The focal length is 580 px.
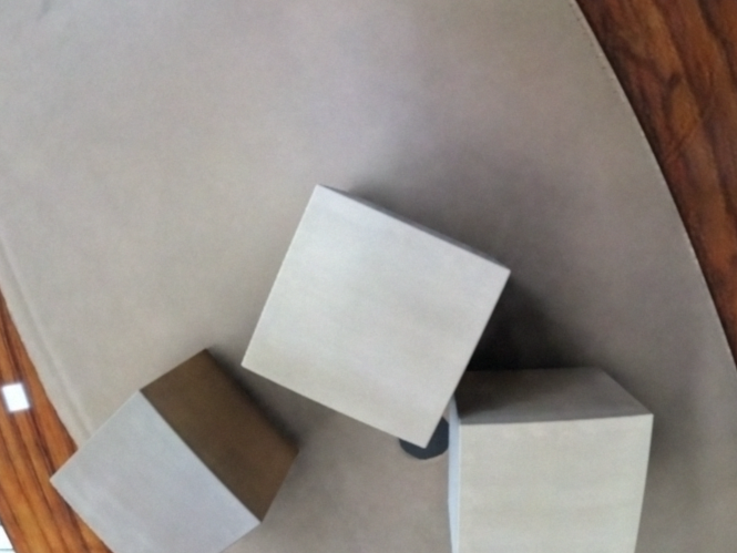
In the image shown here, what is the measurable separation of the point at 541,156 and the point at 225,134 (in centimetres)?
12.5

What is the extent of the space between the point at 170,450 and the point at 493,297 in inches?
4.40

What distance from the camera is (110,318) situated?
0.772ft

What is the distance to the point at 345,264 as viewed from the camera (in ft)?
0.532

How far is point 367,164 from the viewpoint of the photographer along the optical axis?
8.54 inches

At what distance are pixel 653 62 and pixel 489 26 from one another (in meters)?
0.073

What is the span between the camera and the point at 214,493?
6.79 inches

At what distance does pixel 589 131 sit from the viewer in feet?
0.682

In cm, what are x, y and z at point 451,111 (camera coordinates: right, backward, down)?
(3.2, -21.2, -6.3)

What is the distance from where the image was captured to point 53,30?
22.3 cm

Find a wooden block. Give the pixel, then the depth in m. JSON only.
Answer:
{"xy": [526, 471], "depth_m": 0.163}

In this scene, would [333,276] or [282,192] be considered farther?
[282,192]

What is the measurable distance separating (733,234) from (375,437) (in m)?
0.175

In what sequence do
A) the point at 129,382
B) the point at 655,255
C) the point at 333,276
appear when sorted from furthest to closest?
the point at 129,382 → the point at 655,255 → the point at 333,276

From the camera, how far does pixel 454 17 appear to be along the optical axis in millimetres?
208

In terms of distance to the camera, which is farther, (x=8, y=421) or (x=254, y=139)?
(x=8, y=421)

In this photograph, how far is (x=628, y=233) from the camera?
21.1cm

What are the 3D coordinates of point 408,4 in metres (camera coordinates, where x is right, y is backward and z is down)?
(0.015, -0.209, -0.107)
